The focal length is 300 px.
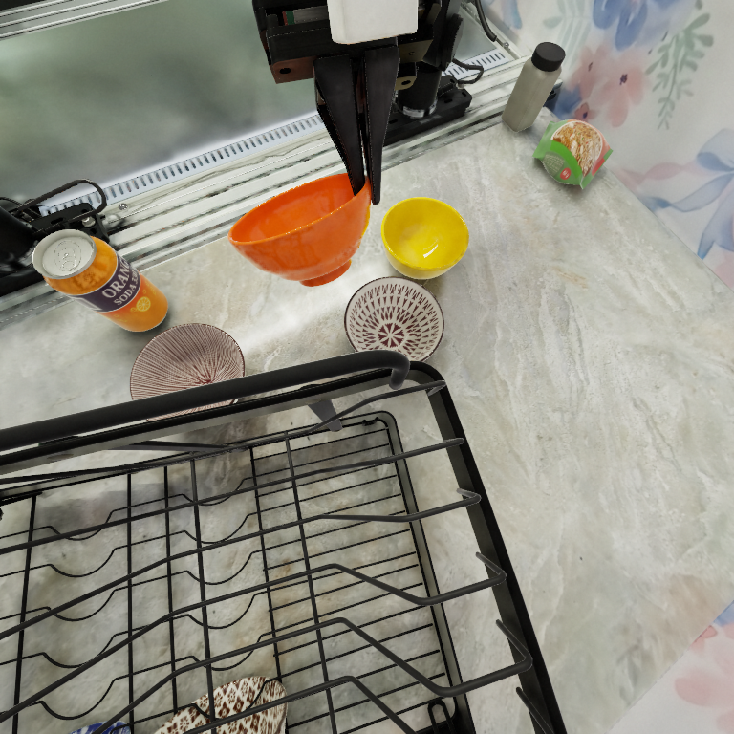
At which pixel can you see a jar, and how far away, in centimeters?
(514, 112), 50.2 centimeters

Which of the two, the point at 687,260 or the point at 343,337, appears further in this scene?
the point at 687,260

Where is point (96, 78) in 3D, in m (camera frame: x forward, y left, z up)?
(0.503, 0.455, 0.484)

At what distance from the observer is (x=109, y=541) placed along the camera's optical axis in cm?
31.4

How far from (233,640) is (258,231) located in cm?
39.2

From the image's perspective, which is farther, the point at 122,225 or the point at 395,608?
the point at 122,225

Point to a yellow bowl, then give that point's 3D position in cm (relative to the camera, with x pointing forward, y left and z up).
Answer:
[414, 226], at (42.4, -6.7, 19.8)

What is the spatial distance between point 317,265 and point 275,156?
387 mm

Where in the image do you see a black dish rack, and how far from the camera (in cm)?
[525, 652], 9.4 cm

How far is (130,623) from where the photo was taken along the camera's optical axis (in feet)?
0.90

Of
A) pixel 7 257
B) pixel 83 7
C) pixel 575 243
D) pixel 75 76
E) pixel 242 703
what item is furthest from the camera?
pixel 83 7

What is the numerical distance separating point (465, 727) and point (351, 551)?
0.531ft

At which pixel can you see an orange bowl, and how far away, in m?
(324, 218), 0.185 m

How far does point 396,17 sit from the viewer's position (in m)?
0.11

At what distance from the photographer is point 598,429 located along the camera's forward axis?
0.38m

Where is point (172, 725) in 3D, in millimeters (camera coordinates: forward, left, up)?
(250, 162, -300)

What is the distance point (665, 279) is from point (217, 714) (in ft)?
2.46

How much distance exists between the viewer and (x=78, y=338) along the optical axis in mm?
375

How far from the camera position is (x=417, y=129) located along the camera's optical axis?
0.50 m

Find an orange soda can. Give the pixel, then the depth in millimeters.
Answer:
(75,273), 271 millimeters

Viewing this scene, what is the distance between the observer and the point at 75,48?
0.52 meters

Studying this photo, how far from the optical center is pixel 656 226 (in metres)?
0.48
